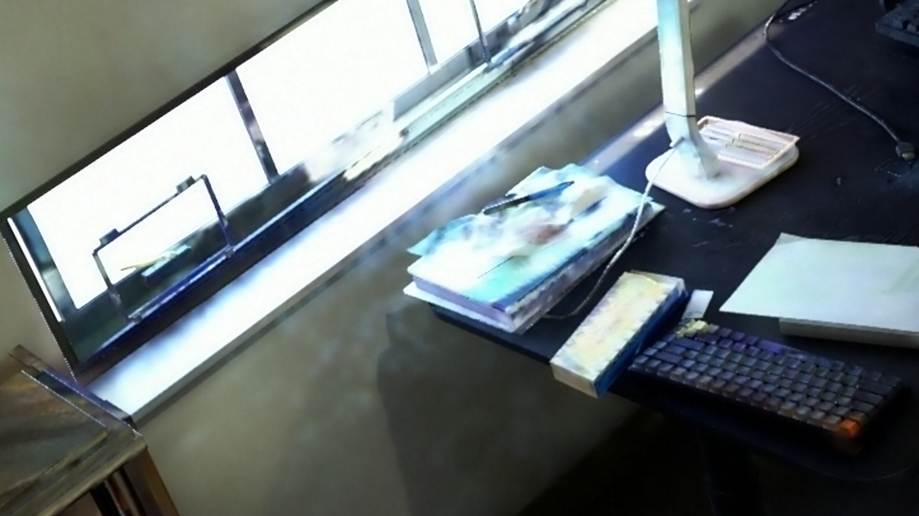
Query: What's the camera depth reading for the white paper sheet near <876, 275>, in centimeters?
Result: Somewhere near 207 centimetres.
Query: Along the viewing direction, how far away is the keyboard near <774, 375>, in centimeters?
Result: It's about 197 centimetres away.
Query: How long is the keyboard near <774, 375> in actual size, in centimeters?
Result: Roughly 31 centimetres.
